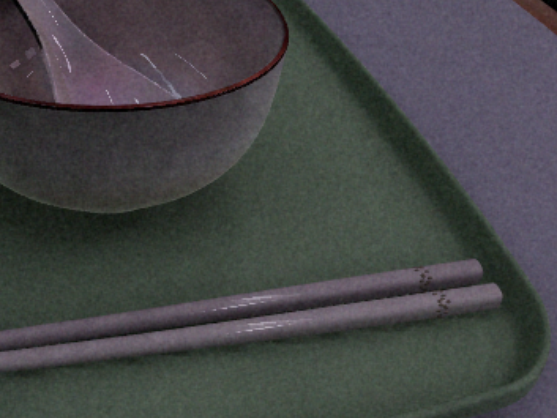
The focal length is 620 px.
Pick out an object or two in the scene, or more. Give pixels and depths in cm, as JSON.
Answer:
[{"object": "white soup spoon", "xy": [95, 76], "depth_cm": 22.0}, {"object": "white chopstick", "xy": [264, 305], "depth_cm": 18.5}]

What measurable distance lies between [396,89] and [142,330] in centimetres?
20.9

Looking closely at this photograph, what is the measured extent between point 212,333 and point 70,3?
0.149m

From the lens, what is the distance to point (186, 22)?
0.244m

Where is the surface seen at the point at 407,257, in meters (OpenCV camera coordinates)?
(0.047, 0.017, 0.221)

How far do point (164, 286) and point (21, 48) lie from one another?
0.381ft

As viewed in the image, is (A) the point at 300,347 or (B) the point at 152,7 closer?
(A) the point at 300,347

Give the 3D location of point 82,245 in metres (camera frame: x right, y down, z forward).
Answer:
(-0.065, 0.011, 0.199)

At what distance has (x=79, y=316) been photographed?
177 mm

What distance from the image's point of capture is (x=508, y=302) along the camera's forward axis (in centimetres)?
21.0

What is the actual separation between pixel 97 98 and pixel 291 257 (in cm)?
9.1

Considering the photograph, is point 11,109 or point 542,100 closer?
point 11,109

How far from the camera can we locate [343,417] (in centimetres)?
16.7

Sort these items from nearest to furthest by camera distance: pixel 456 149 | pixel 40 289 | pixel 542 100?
pixel 40 289 < pixel 456 149 < pixel 542 100

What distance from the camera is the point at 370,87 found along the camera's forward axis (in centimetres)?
29.3

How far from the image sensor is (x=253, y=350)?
17.8 cm

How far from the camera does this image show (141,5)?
0.243 m

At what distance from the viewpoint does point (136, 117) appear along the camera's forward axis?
0.152 metres
